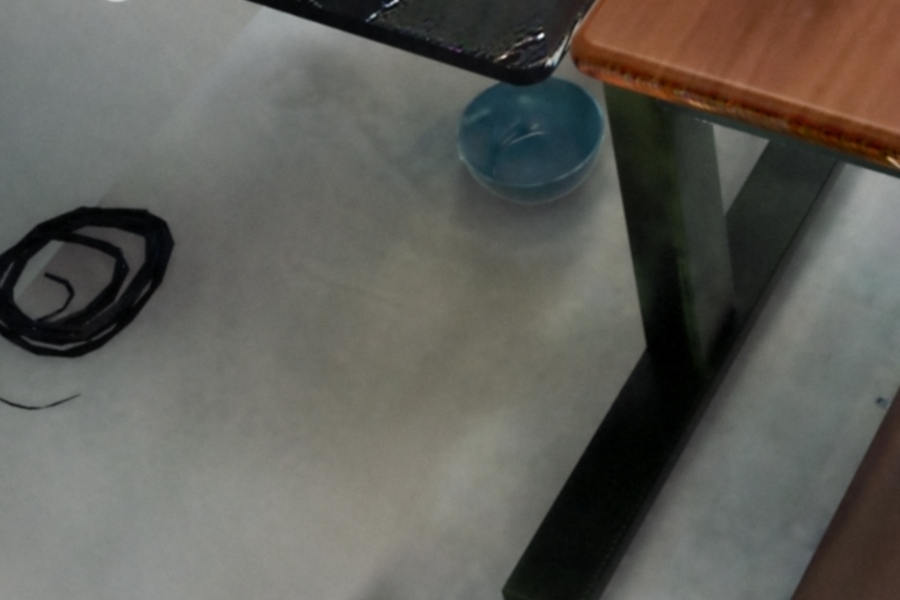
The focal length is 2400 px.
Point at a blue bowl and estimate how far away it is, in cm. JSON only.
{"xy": [504, 144], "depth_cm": 236.8}
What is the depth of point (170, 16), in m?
2.59
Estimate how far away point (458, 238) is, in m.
2.30
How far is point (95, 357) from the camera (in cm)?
228.0
